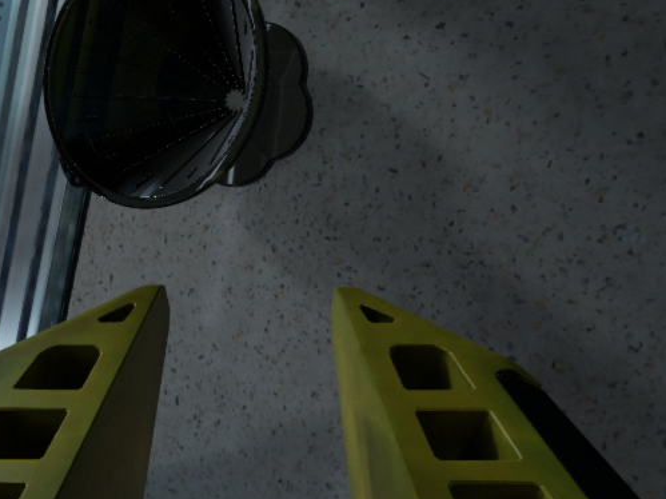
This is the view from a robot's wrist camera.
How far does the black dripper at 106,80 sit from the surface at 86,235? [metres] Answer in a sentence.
The segment joining the surface at 86,235 and the black dripper at 106,80 has a length of 0.133 metres.
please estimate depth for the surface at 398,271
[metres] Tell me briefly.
The scene depth at the surface at 398,271 is 0.216 metres.
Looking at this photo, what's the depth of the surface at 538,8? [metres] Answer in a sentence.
From the viewpoint of this photo, the surface at 538,8 is 0.175 metres away.
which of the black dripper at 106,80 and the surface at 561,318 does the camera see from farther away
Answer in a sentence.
Checking the black dripper at 106,80 against the surface at 561,318, the farther from the camera turns out to be the surface at 561,318.
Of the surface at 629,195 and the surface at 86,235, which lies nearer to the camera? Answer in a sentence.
Measured from the camera, the closer of the surface at 629,195 and the surface at 86,235 is the surface at 629,195.
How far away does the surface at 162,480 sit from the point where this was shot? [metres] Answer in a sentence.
The camera is separated from the surface at 162,480 by 0.277 metres.
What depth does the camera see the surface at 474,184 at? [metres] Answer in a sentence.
The range from the camera to the surface at 474,184 is 0.199 metres.
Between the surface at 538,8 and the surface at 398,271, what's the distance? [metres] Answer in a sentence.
The real-world distance between the surface at 538,8 and the surface at 398,271 is approximately 0.136 metres.
